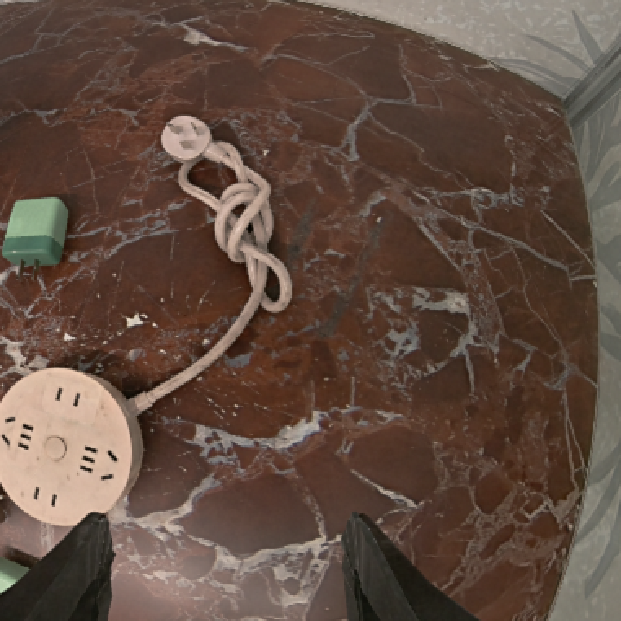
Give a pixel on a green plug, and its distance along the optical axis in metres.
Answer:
[25,243], 0.225 metres

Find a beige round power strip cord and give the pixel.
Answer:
(212, 359)

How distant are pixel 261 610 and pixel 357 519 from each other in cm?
20.8

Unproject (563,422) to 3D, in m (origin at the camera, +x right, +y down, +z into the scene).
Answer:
(0.226, 0.088, 0.300)

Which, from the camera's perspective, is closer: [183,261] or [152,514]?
[152,514]

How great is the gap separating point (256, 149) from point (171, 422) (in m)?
0.22

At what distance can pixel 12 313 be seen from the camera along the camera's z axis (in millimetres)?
237

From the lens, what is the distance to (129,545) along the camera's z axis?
21.5 centimetres

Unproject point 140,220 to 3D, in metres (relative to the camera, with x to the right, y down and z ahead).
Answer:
(-0.121, -0.068, 0.272)

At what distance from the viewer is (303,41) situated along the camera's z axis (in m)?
0.35

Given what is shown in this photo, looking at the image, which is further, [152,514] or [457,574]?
[457,574]

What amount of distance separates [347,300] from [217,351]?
0.10 meters

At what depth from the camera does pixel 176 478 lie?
0.766 ft

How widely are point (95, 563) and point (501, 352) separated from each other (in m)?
0.31

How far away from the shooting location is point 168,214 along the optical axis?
27.7 centimetres

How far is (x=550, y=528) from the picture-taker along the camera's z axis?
0.28 meters

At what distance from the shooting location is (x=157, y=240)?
0.888 ft

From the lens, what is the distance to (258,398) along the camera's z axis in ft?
0.84

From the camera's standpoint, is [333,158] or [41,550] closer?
[41,550]
